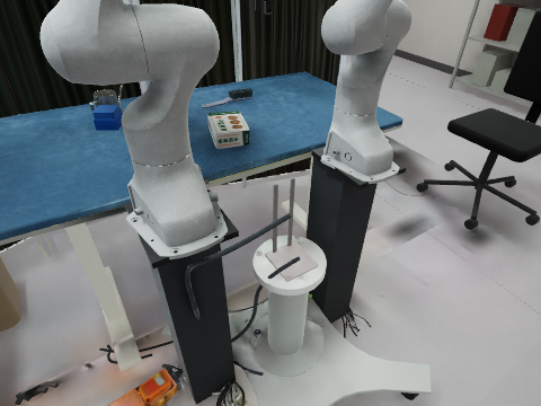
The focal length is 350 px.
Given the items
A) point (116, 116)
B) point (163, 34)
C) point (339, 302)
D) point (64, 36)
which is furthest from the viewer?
point (339, 302)

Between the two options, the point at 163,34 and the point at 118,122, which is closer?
the point at 163,34

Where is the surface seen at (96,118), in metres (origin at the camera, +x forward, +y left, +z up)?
(1.065, 0.509, 0.246)

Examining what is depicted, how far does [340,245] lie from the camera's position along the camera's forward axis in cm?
108.4

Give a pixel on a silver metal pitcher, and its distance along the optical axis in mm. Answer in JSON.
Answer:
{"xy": [112, 98], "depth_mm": 1116}

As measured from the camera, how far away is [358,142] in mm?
855

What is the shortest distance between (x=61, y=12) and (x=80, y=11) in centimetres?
2.7

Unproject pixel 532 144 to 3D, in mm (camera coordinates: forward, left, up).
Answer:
(1598, -1285, 285)

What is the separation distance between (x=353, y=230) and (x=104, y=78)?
2.585 ft

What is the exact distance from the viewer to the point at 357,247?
3.768 feet

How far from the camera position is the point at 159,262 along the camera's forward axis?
645 mm

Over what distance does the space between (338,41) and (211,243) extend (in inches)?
19.08

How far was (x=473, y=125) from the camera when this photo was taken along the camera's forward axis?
1765mm

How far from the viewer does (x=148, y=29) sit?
0.53m

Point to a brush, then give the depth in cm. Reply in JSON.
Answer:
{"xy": [232, 94], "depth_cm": 126.7}

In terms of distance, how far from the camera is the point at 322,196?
1030 mm

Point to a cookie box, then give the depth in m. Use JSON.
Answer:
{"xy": [230, 135], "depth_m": 0.989}

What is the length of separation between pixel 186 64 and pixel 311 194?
611 millimetres

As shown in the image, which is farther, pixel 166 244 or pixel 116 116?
pixel 116 116

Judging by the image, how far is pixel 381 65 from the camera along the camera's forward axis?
0.80 meters
